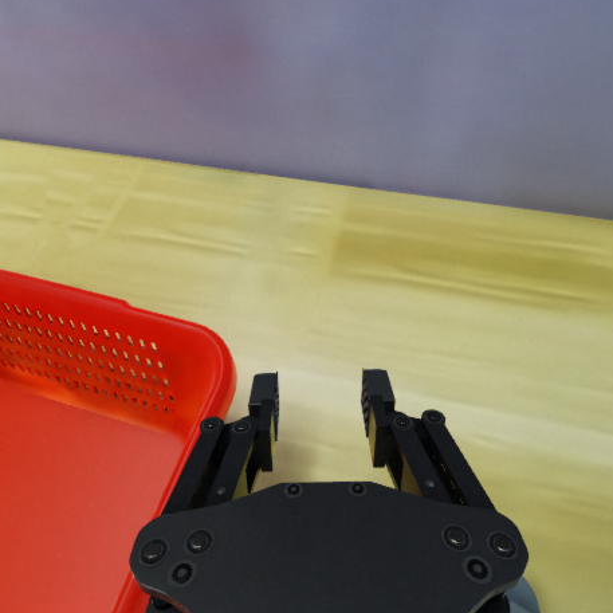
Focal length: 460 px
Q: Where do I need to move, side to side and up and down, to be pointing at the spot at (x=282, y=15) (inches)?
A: Shift 0.8 inches left and 5.2 inches up.
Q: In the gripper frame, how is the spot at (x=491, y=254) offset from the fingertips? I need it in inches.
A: Shift 5.8 inches right, 1.5 inches down and 8.2 inches forward.
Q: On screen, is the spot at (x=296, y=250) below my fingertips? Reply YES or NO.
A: NO.
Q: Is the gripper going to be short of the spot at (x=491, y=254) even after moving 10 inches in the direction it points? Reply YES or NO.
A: NO
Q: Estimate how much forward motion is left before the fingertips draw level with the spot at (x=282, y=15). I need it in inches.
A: 9.1 inches or so.
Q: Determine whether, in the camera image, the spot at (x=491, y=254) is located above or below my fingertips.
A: In the camera image, the spot at (x=491, y=254) is above the fingertips.
